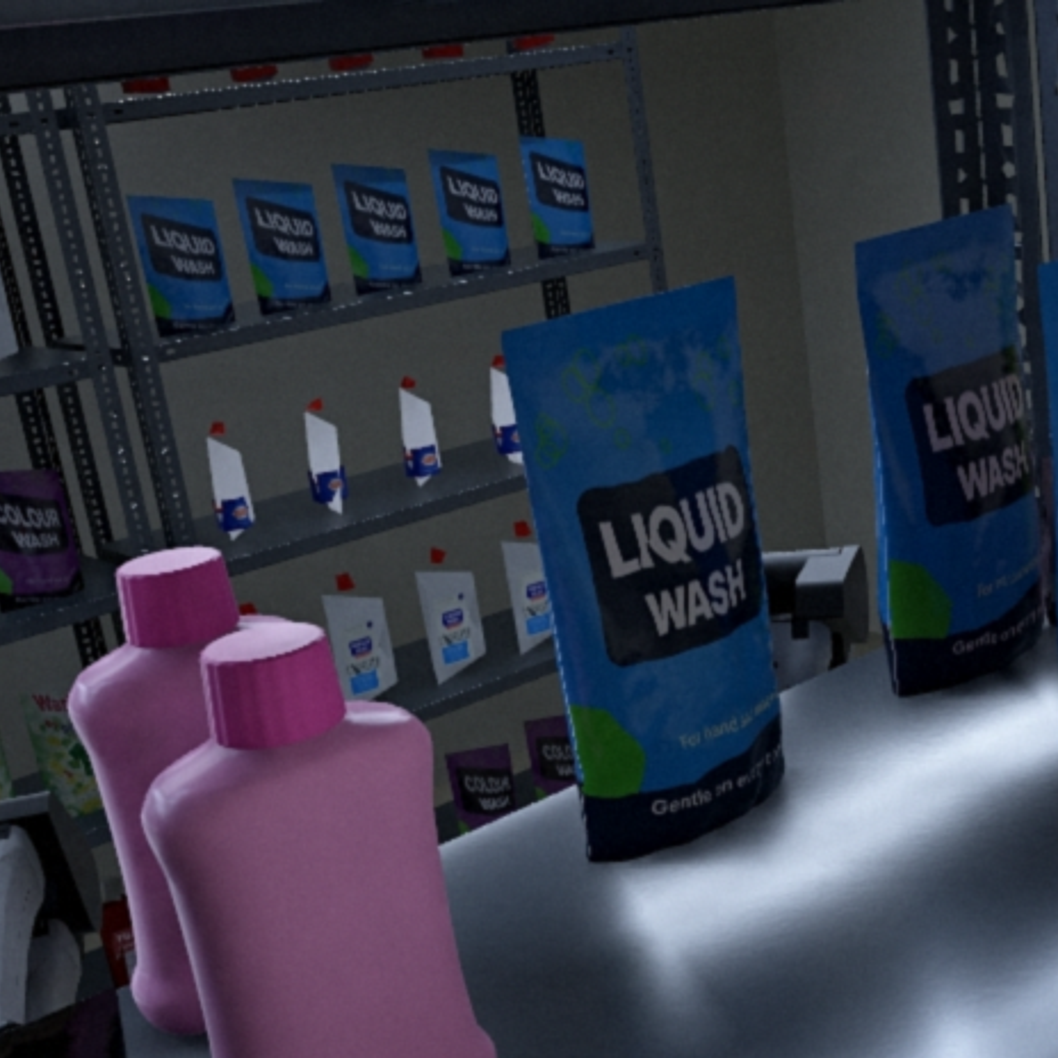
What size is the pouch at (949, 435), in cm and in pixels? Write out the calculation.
True span: about 24.1 cm
Edges: (935, 221), (966, 681)
Span in the image = sqrt((966 - 935)^2 + (681 - 221)^2) = 461 px
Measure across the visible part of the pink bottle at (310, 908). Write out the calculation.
True span: about 8.5 cm
Edges: (182, 936), (444, 879)
Span in the image = sqrt((444 - 182)^2 + (936 - 879)^2) = 268 px
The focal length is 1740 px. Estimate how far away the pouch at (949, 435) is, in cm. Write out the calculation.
Depth = focal length * true span / span in the image = 1740 * 24.1 / 461 = 91.0 cm
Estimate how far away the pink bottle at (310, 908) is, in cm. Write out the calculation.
Depth = focal length * true span / span in the image = 1740 * 8.5 / 268 = 55.2 cm
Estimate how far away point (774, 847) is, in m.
0.777
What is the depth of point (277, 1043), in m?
0.546
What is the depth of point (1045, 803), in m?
0.787
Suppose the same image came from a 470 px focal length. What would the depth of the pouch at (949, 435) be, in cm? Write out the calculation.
Depth = focal length * true span / span in the image = 470 * 24.1 / 461 = 24.6 cm
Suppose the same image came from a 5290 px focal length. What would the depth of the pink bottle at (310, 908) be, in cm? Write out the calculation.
Depth = focal length * true span / span in the image = 5290 * 8.5 / 268 = 167.8 cm
